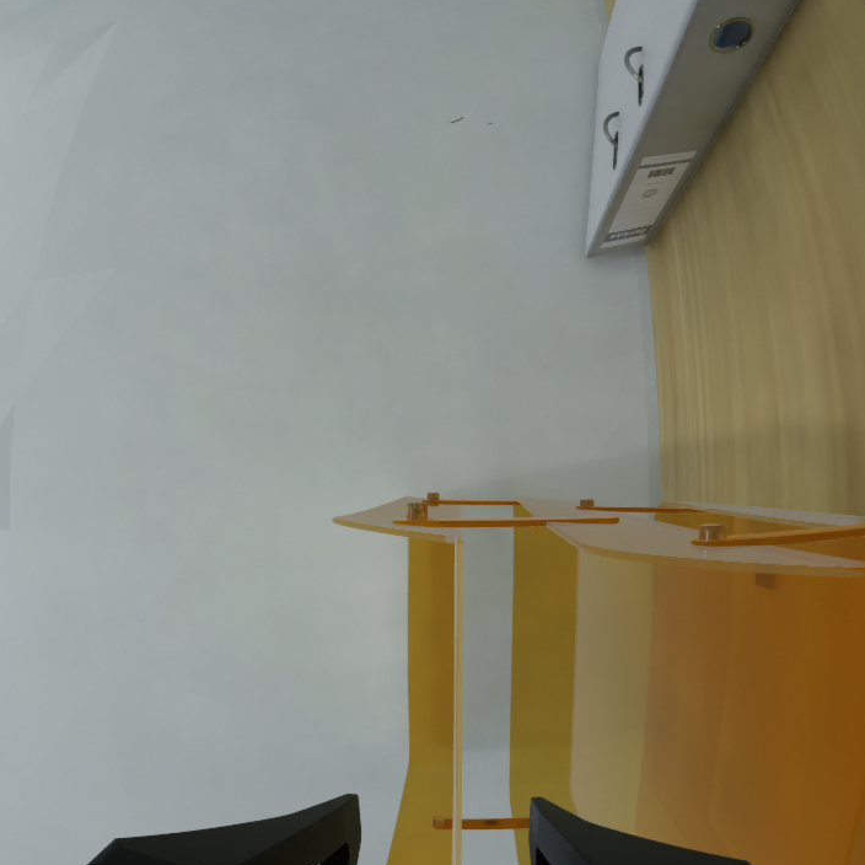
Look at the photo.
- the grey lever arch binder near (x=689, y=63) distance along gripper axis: 11.2 cm.
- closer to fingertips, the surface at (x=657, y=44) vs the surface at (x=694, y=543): The surface at (x=694, y=543).
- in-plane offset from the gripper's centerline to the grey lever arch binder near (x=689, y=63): 13.3 cm to the right / 32.0 cm up.
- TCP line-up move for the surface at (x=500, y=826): 2.9 cm to the right / 18.3 cm down.
